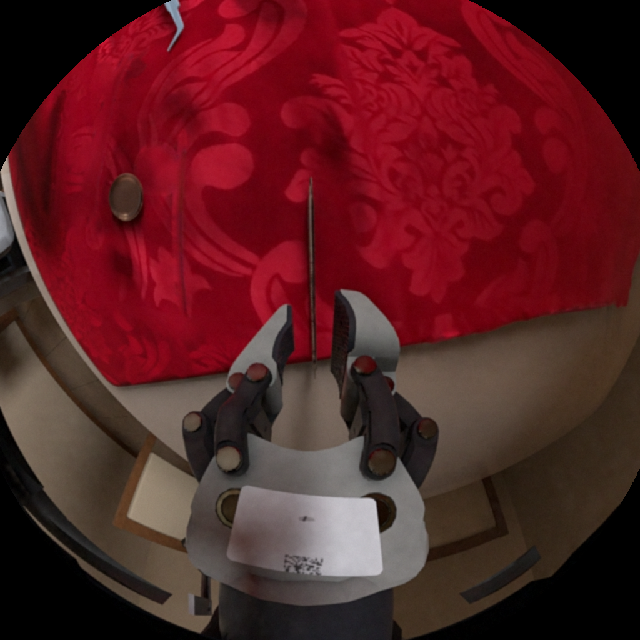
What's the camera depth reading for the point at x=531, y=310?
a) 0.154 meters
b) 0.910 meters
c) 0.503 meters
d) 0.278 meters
a)
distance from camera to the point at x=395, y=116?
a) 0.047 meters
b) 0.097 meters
b)
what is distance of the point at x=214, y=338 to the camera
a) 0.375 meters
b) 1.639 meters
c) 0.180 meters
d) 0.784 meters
c)
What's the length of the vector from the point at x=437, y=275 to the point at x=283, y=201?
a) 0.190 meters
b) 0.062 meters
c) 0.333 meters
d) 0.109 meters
d)
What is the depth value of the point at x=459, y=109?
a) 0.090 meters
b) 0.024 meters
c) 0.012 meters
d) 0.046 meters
a)
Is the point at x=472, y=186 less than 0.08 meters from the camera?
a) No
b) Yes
a)
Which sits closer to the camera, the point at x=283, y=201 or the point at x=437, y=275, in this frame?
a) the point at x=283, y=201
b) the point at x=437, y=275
a)
